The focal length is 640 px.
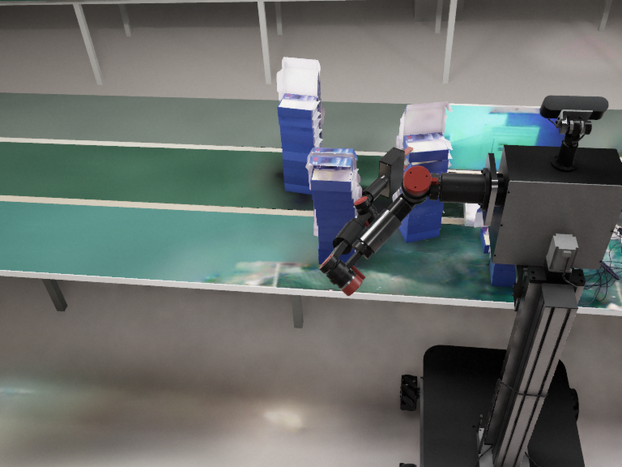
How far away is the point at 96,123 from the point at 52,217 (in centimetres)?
69.8

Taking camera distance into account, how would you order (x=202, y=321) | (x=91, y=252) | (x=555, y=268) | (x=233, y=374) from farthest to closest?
(x=202, y=321) > (x=233, y=374) > (x=91, y=252) > (x=555, y=268)

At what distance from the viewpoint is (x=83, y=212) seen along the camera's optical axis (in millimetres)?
2690

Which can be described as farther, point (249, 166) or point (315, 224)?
point (249, 166)

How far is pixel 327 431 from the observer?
270.1 cm

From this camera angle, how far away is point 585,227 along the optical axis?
1703 millimetres

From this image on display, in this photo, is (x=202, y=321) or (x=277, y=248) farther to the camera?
(x=202, y=321)

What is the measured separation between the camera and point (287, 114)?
2.458m

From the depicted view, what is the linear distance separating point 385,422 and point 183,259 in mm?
1093

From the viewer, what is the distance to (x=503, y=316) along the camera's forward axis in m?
3.105

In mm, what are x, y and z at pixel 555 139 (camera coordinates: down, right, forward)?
(-354, 920, 2419)

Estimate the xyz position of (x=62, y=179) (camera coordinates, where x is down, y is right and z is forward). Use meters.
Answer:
(-0.239, -1.103, 2.863)

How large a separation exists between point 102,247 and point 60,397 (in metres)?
0.825

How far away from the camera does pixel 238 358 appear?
2.995 m

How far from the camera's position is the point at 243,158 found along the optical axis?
9.570 feet

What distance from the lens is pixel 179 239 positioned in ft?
8.334

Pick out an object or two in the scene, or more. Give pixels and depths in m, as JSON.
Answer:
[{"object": "open blue box", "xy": [421, 122], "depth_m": 2.183}]

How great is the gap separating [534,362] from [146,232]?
5.075ft
